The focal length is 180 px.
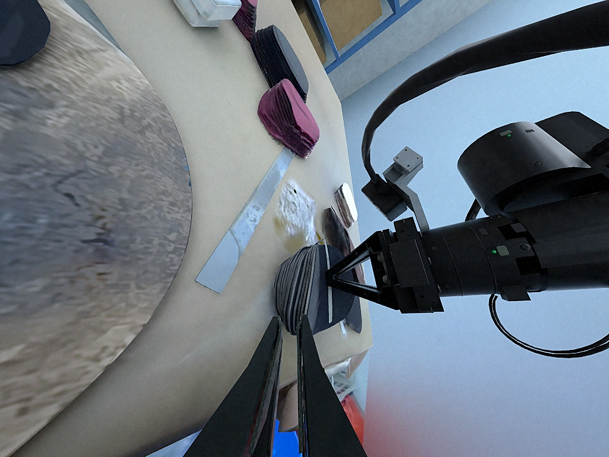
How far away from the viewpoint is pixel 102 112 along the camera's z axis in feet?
0.349

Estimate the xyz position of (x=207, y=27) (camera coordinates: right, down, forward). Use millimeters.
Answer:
(-122, -255, 223)

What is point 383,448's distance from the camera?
1.024 meters

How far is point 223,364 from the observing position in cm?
14.0

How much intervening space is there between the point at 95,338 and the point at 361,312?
0.435m

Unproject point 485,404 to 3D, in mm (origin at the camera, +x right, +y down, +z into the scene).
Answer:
(902, 878, 877)

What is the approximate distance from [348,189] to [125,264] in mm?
478

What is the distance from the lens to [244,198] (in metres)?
0.202

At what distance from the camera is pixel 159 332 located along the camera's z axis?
0.113 meters

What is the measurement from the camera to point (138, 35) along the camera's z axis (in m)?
0.149

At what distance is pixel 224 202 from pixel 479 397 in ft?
4.908

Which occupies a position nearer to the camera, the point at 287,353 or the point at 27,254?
the point at 27,254

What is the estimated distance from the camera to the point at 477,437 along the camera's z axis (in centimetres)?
85.8

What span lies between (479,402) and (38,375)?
1.525 m

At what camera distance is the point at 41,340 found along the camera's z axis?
72 mm

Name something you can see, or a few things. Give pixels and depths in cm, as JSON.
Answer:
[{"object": "steel ruler", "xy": [214, 279], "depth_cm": 14.9}]

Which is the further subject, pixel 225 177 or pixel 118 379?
pixel 225 177

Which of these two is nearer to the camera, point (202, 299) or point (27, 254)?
point (27, 254)
